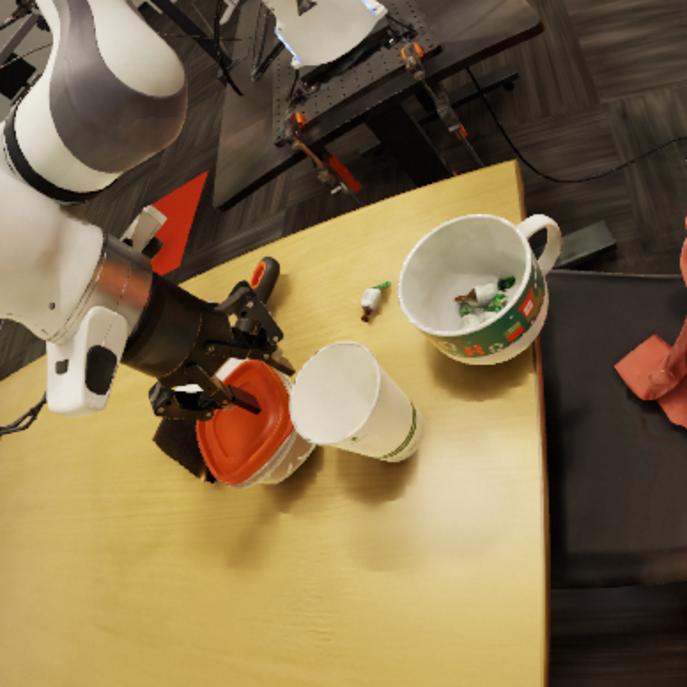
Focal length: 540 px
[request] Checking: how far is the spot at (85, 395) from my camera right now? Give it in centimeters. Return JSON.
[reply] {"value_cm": 32.8}
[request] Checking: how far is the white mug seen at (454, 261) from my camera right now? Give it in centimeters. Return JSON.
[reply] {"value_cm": 50.3}
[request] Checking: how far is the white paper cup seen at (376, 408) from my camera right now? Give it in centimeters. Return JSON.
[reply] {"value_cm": 41.0}
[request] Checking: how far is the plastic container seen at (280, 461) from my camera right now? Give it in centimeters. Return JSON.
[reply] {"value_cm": 49.6}
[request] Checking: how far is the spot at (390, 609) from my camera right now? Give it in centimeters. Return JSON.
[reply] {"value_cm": 43.3}
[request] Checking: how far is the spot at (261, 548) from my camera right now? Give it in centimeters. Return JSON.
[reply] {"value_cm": 54.5}
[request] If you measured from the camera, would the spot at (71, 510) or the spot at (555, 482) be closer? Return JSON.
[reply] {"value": "spot at (555, 482)"}
